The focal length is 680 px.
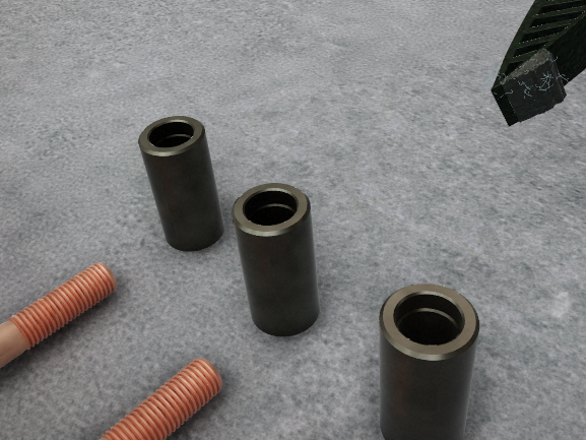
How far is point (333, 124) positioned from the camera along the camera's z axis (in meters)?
0.239

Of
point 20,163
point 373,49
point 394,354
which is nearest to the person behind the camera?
point 394,354

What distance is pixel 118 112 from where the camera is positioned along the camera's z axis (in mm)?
257

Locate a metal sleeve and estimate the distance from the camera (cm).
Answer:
(414,371), 12.3 cm

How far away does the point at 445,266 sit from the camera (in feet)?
0.605

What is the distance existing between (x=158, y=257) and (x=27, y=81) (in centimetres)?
13.3

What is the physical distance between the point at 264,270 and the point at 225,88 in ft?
0.419

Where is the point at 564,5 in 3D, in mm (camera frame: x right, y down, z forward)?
(62, -49, 154)

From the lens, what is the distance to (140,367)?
168mm

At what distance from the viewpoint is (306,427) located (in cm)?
15.2

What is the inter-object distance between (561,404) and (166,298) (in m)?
0.100

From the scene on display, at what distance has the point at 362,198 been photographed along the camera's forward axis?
0.208 meters

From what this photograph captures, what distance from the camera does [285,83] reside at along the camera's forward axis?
0.262 meters

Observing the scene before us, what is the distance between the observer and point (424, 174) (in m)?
0.214

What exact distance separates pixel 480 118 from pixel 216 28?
0.132 meters

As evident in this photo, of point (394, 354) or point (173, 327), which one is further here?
point (173, 327)

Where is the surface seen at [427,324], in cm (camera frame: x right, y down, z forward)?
(2.6, 2.1, 13.6)
